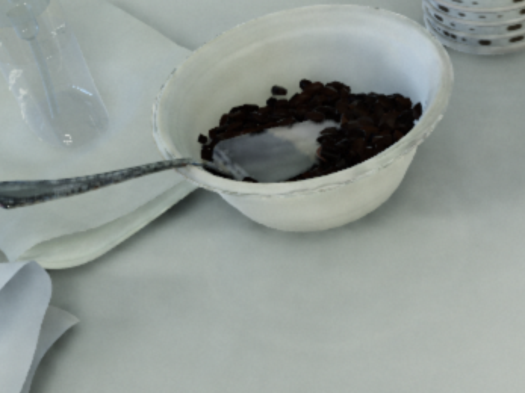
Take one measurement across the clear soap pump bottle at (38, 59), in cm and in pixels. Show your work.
Actual size ≈ 4.8 cm
Endpoints: (3, 74), (76, 43)
Apparent size = sqrt((76 - 3)^2 + (74 - 43)^2) = 79 px
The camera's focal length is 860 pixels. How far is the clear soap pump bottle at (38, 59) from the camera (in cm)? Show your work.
Depth = focal length * actual size / apparent size = 860 * 4.8 / 79 = 52.3 cm
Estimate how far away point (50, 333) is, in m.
0.408
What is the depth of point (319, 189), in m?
0.377
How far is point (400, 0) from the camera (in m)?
0.597
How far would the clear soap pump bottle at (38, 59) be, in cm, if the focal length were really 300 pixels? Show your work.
Depth = focal length * actual size / apparent size = 300 * 4.8 / 79 = 18.2 cm
